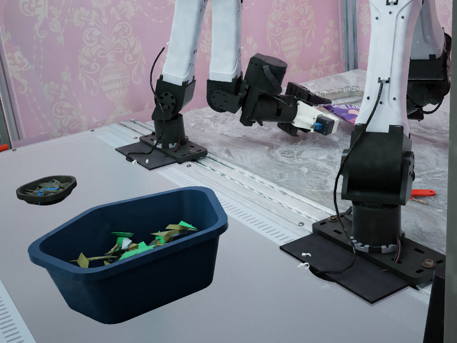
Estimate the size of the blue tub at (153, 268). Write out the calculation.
Physical size ≈ 22.1 cm
Edges: (56, 285), (227, 215)
Apparent size = sqrt((227 - 56)^2 + (285 - 215)^2) = 185 px
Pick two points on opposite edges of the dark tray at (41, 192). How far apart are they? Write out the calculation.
Physical size ≈ 10.3 cm
Edges: (18, 198), (76, 183)
Apparent size = sqrt((76 - 18)^2 + (198 - 183)^2) = 60 px
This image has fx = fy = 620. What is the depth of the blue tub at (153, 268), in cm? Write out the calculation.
Depth = focal length * physical size / apparent size = 620 * 22.1 / 185 = 74.1 cm
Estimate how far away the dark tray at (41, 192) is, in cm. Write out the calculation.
Depth = focal length * physical size / apparent size = 620 * 10.3 / 60 = 106.4 cm
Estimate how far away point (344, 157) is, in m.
0.81
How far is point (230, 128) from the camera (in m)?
1.42
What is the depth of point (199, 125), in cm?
147.5
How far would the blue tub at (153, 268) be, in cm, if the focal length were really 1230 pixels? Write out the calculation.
Depth = focal length * physical size / apparent size = 1230 * 22.1 / 185 = 146.9 cm
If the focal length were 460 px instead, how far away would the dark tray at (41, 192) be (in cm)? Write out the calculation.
Depth = focal length * physical size / apparent size = 460 * 10.3 / 60 = 79.0 cm
